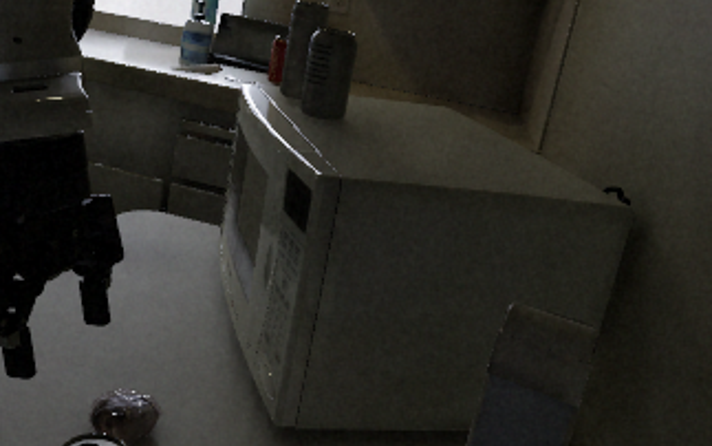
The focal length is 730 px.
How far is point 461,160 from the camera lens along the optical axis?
92.0 cm

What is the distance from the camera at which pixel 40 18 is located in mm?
456

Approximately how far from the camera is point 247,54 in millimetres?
2053

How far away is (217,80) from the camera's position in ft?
5.834

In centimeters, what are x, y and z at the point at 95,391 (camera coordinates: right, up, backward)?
(-30.2, -19.3, -83.5)

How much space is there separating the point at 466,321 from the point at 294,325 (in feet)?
0.642

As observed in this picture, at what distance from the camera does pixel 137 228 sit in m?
1.321

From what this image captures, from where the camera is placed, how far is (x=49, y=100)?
1.405ft

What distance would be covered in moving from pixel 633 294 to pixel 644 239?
61 mm

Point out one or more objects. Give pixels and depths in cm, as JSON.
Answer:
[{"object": "white microwave", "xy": [367, 277], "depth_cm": 78.6}, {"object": "silver soda can", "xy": [342, 51], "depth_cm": 98.1}]

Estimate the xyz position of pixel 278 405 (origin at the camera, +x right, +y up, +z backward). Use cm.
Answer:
(-8.8, -19.7, -81.8)

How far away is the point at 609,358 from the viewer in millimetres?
883

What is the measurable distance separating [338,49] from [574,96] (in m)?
0.609

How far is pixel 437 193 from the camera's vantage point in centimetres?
77.5
